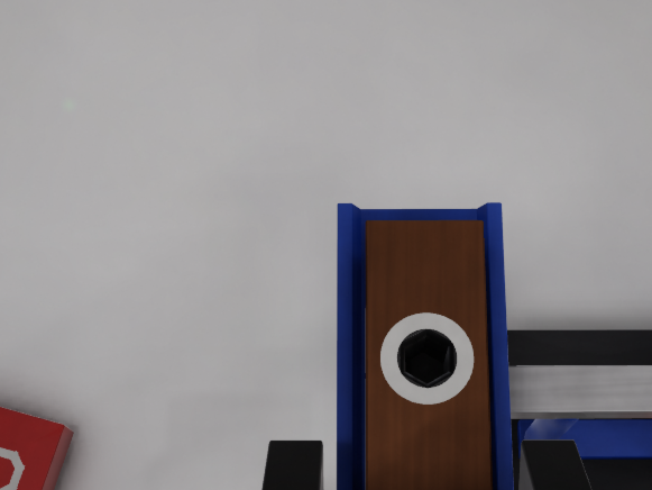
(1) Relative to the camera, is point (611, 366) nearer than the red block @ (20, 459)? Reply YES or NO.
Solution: YES
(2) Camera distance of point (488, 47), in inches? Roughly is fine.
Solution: 11 inches
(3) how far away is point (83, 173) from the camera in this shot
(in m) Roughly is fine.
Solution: 0.28 metres
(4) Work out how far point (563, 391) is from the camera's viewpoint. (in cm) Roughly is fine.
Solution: 20 centimetres
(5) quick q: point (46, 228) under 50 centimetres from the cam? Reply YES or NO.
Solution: YES
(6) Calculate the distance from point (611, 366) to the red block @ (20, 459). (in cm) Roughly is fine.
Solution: 12 centimetres
